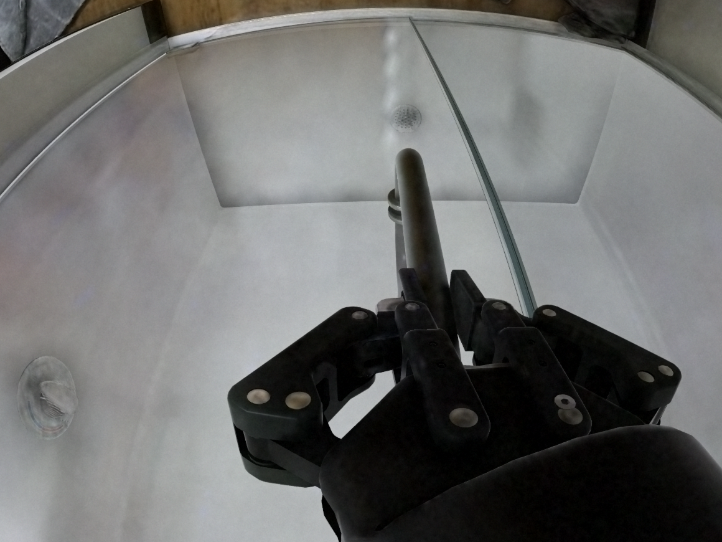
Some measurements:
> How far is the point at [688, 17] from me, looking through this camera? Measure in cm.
56.4cm.
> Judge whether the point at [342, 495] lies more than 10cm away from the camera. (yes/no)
No.
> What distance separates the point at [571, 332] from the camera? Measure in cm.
11.1cm.
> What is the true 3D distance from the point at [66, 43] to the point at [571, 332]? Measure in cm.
99.0cm.
